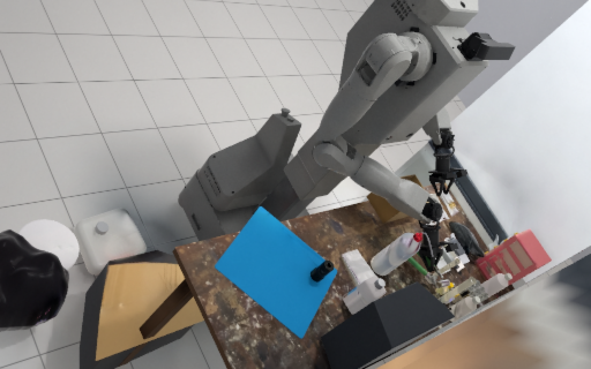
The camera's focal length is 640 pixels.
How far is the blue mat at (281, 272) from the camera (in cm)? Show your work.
Physical size ≈ 34.5 cm
Opposite edges: (237, 236), (319, 304)
Apparent size = √((319 - 237)² + (304 - 236)²) = 107 px
Depth = focal length × physical size / apparent size = 640 × 34.5 / 107 = 206.4 cm
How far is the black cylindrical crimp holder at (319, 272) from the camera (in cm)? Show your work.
Physical size ≈ 8.7 cm
Opposite edges: (311, 278), (332, 263)
Apparent size = √((332 - 311)² + (278 - 263)²) = 26 px
Depth = focal length × physical size / apparent size = 640 × 8.7 / 26 = 214.2 cm
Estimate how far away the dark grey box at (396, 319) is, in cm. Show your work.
Physical size ≈ 38.2 cm
Opposite edges: (326, 356), (437, 298)
Apparent size = √((437 - 326)² + (356 - 298)²) = 125 px
Depth = focal length × physical size / apparent size = 640 × 38.2 / 125 = 195.6 cm
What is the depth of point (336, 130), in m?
2.143
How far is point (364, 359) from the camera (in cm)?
184.2
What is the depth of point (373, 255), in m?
2.346
